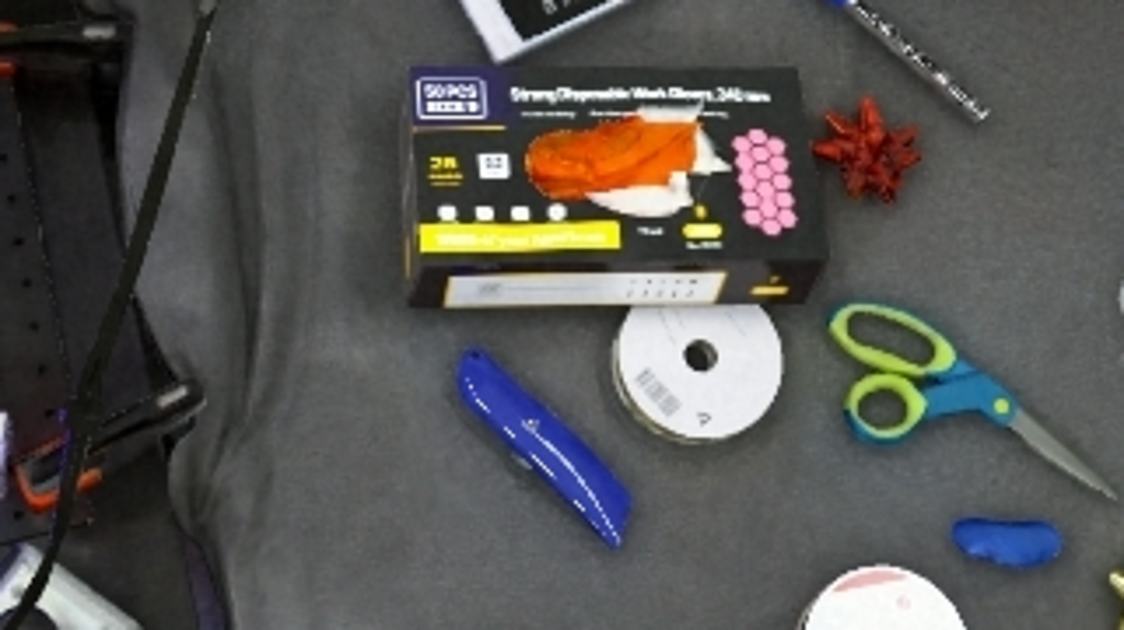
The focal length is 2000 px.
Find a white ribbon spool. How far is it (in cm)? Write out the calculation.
Pixel: (751, 355)
Edges: (613, 374), (780, 374)
Span in pixels = 780 - 613 = 167 px
True span ≈ 10.1 cm
Distance = focal length · true span / span in pixels = 2000 · 10.1 / 167 = 121.0 cm
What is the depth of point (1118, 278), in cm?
127.7
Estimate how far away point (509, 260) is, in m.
1.12
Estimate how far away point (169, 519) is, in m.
1.11
